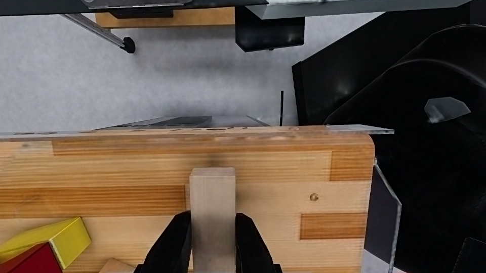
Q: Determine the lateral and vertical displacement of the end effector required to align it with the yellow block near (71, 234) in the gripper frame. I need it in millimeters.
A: left 128mm; down 29mm
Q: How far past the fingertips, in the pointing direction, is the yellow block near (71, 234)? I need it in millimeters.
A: 24mm
